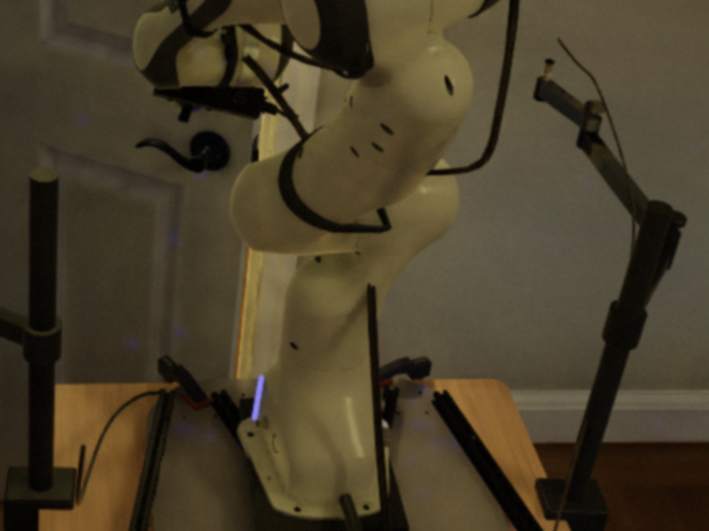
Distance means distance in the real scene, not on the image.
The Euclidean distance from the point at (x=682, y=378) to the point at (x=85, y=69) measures 1.5 meters.
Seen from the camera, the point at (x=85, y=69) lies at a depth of 1.9 meters.
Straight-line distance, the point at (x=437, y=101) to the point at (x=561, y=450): 1.8 meters.
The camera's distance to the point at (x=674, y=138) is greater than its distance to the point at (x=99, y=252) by 0.4 meters.
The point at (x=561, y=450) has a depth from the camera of 2.9 meters.
